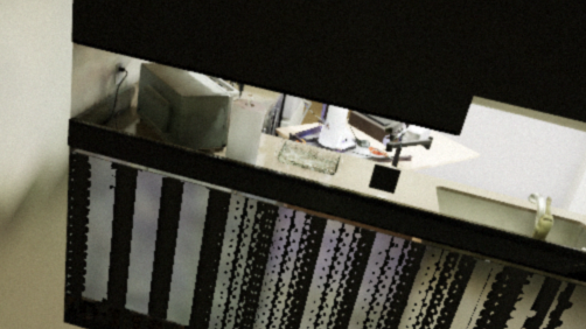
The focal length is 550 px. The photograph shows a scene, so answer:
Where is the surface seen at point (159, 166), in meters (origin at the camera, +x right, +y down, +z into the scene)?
(-0.550, 0.007, 2.270)

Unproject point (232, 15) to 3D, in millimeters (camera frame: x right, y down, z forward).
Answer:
(-216, -535, 1981)

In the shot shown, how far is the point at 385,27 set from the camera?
6.258 feet

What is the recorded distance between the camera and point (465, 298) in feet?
7.46

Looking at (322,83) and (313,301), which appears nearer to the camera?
(322,83)

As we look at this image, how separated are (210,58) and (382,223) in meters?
0.92

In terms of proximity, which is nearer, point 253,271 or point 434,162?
point 253,271

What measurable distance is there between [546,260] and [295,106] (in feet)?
7.16

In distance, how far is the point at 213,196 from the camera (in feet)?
7.51

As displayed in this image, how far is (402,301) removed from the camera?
2325 mm

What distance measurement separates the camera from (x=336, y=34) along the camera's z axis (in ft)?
6.38

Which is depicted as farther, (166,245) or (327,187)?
(166,245)

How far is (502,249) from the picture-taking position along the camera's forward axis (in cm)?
215.2

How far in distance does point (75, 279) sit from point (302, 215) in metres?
1.16

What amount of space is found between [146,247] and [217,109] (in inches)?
27.46

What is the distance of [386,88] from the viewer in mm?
1988

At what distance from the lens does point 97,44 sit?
2111mm
